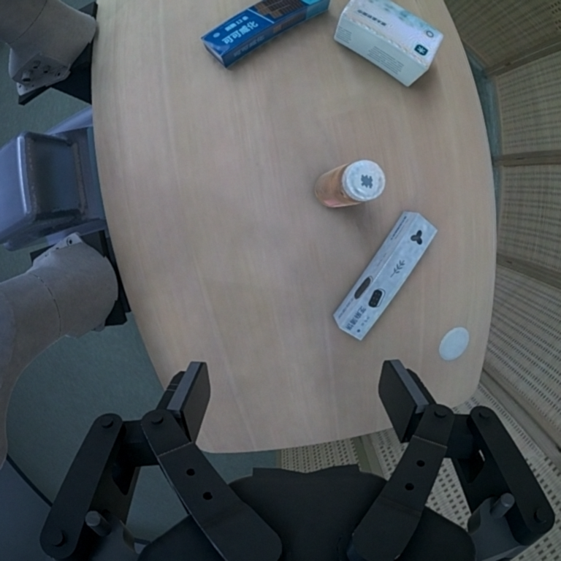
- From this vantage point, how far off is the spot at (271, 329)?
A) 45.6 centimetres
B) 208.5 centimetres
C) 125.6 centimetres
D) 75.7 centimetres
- A
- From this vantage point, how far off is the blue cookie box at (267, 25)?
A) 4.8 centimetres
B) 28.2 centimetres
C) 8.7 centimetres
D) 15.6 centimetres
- B
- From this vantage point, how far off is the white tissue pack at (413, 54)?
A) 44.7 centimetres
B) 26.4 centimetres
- B
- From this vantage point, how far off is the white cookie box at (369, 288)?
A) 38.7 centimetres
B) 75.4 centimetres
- A
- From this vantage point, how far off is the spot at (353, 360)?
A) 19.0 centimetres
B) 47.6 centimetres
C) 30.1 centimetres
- B
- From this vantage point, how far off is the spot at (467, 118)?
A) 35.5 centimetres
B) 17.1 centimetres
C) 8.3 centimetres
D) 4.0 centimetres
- A
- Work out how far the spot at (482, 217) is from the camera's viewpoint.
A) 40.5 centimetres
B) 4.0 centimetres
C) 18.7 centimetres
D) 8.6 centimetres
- A
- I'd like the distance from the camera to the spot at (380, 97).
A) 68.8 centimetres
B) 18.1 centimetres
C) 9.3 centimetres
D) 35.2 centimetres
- D
